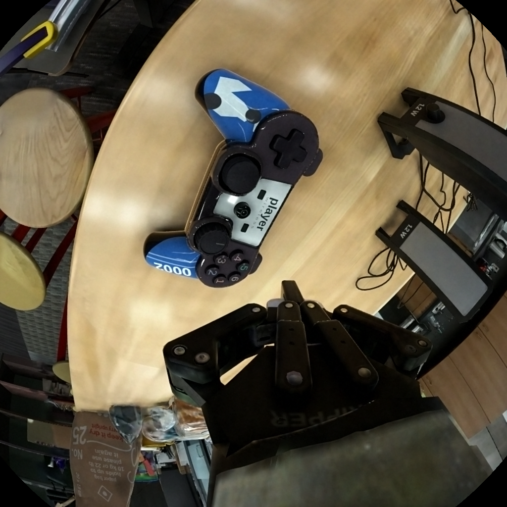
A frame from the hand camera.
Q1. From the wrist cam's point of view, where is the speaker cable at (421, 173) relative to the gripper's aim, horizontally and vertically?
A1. Right by 202 mm, then up by 113 mm.

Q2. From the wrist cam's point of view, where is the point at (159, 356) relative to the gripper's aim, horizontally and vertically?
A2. Left by 170 mm, then down by 161 mm.

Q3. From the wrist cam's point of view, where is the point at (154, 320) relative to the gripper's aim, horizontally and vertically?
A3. Left by 144 mm, then down by 73 mm.

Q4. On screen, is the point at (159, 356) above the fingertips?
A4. No.

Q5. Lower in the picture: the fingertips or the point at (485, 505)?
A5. The point at (485, 505).

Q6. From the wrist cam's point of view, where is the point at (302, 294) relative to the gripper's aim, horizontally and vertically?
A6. Right by 44 mm, then down by 68 mm.

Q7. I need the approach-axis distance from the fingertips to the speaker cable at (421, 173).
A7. Around 100 mm.

